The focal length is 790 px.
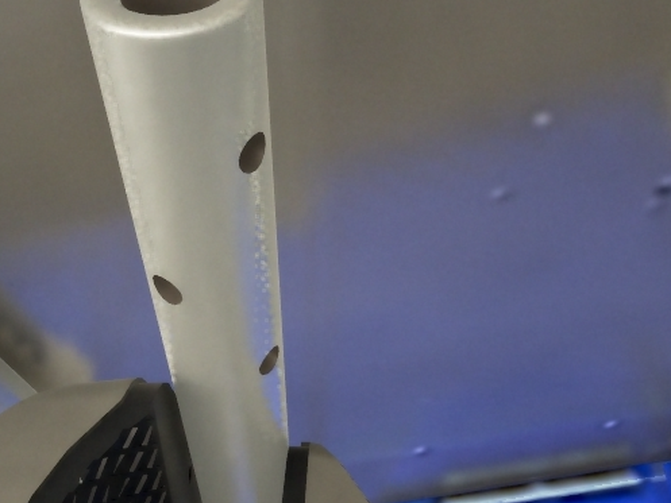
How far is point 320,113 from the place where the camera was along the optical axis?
0.405 feet

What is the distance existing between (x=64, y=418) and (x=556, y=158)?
9.4 centimetres

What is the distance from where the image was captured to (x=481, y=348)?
0.557 ft

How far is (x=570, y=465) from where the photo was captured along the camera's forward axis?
0.686ft

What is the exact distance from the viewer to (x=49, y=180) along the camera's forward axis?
133mm

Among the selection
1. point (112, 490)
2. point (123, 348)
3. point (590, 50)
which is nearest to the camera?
point (112, 490)

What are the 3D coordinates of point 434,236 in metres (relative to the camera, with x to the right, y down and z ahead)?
(0.018, -0.003, 0.144)

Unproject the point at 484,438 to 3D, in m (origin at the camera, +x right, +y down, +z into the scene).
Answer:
(0.037, 0.047, 0.198)

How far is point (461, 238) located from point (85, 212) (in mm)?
67

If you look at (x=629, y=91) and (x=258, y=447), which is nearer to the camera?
(x=258, y=447)

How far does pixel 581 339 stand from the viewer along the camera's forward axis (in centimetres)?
16.8

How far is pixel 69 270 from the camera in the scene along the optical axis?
149mm

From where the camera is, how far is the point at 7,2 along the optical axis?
10.9 cm

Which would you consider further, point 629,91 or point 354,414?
point 354,414

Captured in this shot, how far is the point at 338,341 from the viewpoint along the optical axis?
0.167 metres

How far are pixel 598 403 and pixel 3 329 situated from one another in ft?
0.441

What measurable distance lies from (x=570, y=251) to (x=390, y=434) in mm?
73

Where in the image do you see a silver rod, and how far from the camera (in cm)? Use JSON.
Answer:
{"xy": [185, 89], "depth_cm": 4.8}
